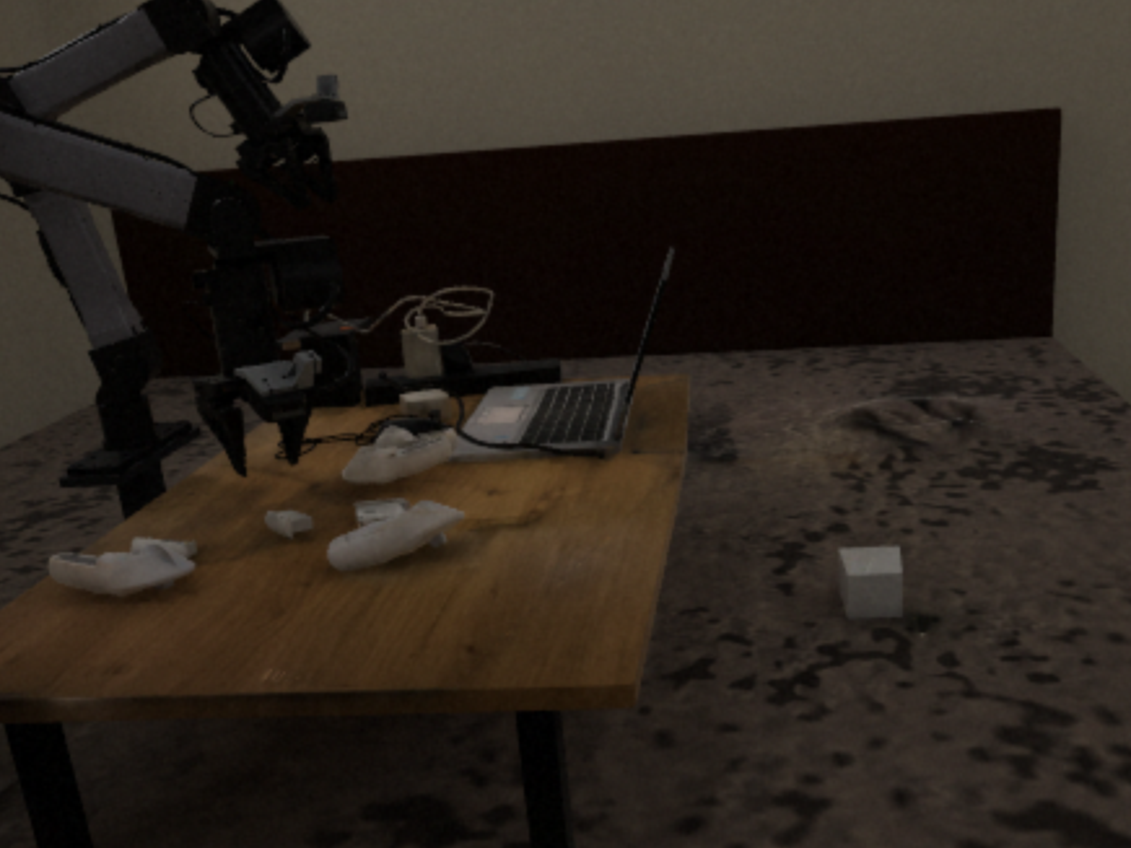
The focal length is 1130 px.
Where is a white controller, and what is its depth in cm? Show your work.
Position in the image: (364, 548)
Endpoints: (337, 570), (456, 510)
Size in the image = sqrt((456 - 337)^2 + (570 - 510)^2) = 133 px
Physical size ≈ 12.4 cm
Depth = focal length * physical size / size in the image = 1130 * 12.4 / 133 = 105.4 cm
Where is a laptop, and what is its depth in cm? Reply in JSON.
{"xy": [582, 426], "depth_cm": 141.9}
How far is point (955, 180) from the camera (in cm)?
253.8
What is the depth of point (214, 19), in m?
1.340
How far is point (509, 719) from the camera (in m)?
1.177
